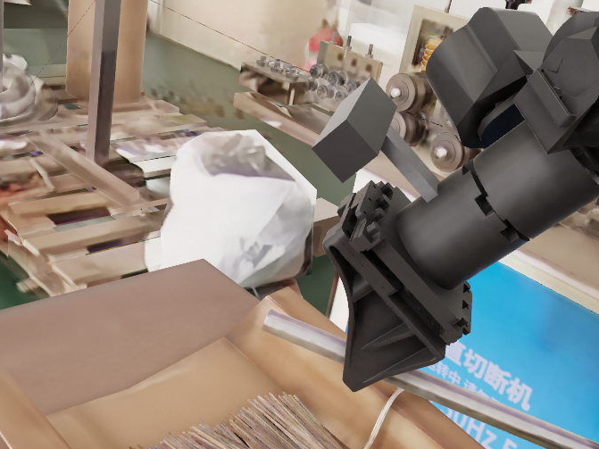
**So how far away from us is pixel x=590, y=436 in this picture? In cm, please.**
105.8

**So how far away from us is the white bag at pixel x=213, y=203 in this picture? In cm, please.**
162.9

**So how far away from us is pixel x=253, y=310 in this picture? In cm, please.**
63.1

